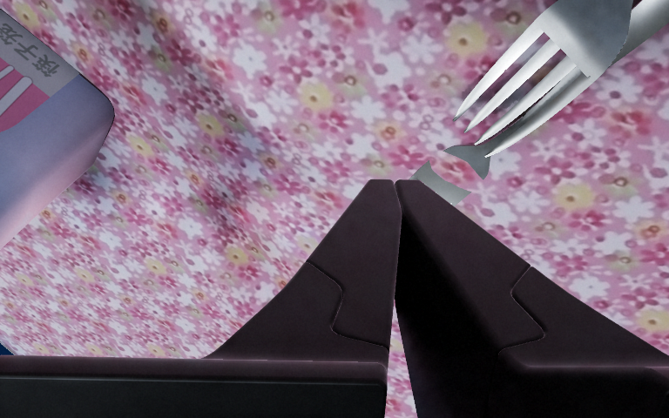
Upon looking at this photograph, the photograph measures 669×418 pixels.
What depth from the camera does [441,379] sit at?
7.8cm

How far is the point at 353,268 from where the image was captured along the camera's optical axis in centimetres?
7.4

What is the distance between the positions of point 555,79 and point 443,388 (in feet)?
0.491

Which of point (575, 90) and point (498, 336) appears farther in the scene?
point (575, 90)

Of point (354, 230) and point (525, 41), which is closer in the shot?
point (354, 230)

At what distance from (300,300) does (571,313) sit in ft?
0.091

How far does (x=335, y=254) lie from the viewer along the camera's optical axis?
0.253 feet

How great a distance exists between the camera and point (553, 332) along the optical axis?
62mm

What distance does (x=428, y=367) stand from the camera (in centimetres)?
8.4

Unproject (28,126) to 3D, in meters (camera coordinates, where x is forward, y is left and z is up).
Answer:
(0.261, 0.124, 0.033)

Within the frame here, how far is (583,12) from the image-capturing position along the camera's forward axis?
189 millimetres

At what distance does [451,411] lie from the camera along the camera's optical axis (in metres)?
0.074

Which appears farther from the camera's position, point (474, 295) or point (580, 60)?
point (580, 60)

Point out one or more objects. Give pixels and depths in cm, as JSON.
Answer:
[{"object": "steel fork", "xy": [594, 47], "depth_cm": 19.1}]

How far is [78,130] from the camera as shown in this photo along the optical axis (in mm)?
276

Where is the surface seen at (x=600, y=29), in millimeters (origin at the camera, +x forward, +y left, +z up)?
(188, -77, 52)

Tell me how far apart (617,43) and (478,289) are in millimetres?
145
